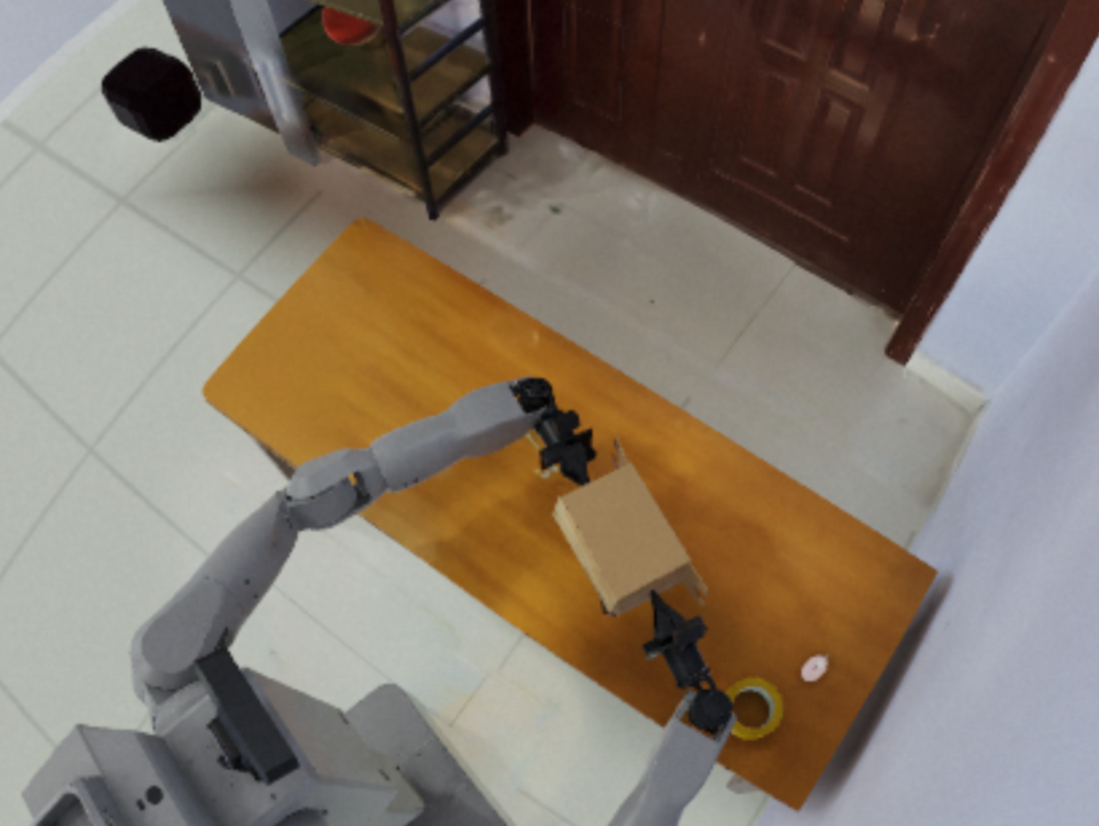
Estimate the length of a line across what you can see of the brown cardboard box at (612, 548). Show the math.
Actual size ≈ 16.1 cm
Opposite edges: (581, 567), (664, 517)
Size in the image = √((664 − 581)² + (567 − 517)²) = 97 px
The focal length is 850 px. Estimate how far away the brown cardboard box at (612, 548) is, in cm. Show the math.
Distance = focal length × actual size / size in the image = 850 × 16.1 / 97 = 141.1 cm
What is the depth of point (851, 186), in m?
2.408
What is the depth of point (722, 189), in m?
2.739
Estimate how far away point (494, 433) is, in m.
1.468
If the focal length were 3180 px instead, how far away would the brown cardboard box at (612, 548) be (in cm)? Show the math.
Distance = focal length × actual size / size in the image = 3180 × 16.1 / 97 = 527.8 cm
